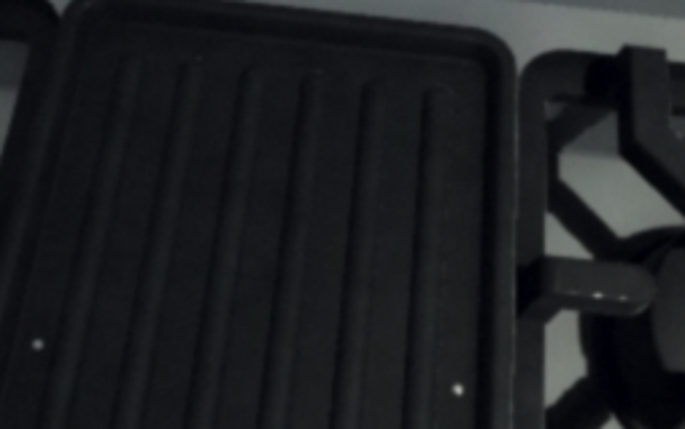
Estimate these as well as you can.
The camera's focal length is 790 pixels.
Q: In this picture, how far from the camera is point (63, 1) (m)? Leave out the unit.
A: 0.190
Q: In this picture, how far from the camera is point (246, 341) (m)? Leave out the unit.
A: 0.157
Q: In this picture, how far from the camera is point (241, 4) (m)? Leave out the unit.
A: 0.183
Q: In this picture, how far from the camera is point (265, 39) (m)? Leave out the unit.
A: 0.186
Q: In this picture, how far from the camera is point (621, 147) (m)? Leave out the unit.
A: 0.179
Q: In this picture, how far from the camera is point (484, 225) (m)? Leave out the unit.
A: 0.169
